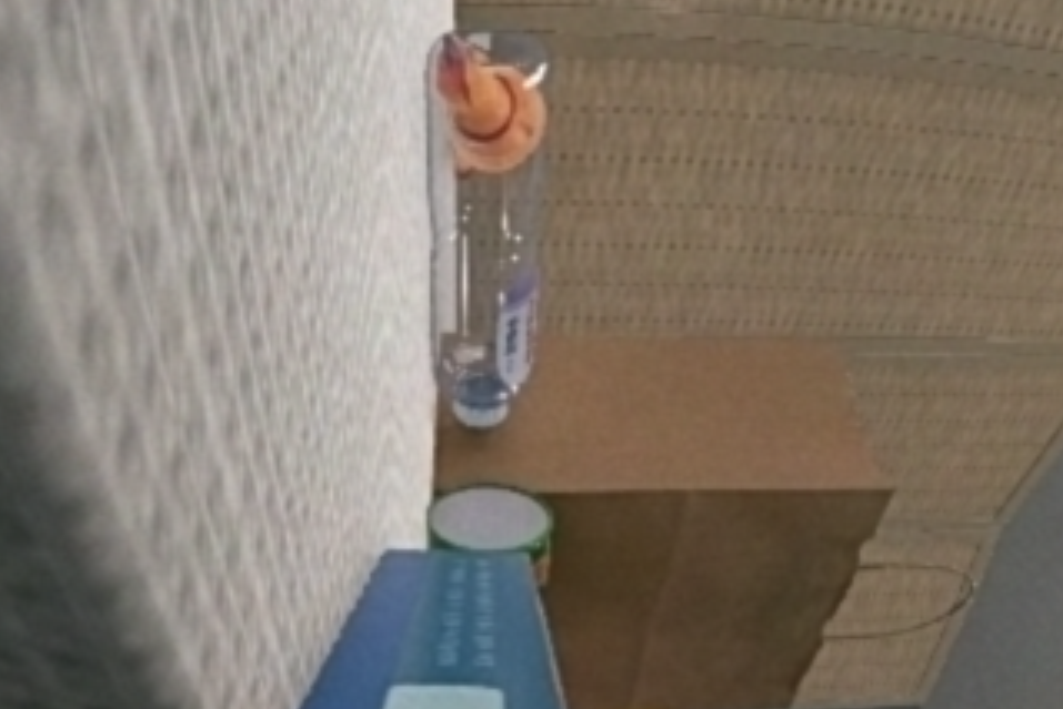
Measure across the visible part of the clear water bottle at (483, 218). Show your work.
Physical size: about 5.2 cm
Edge pixels: (429, 218), (539, 218)
Size in the image = 539 - 429 = 110 px
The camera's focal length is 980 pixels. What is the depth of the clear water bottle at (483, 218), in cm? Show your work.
Depth = focal length * physical size / size in the image = 980 * 5.2 / 110 = 46.3 cm
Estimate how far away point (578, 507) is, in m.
0.56
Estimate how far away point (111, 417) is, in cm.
7.2
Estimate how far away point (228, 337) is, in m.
0.11
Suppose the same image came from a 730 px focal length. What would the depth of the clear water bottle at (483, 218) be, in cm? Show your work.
Depth = focal length * physical size / size in the image = 730 * 5.2 / 110 = 34.5 cm
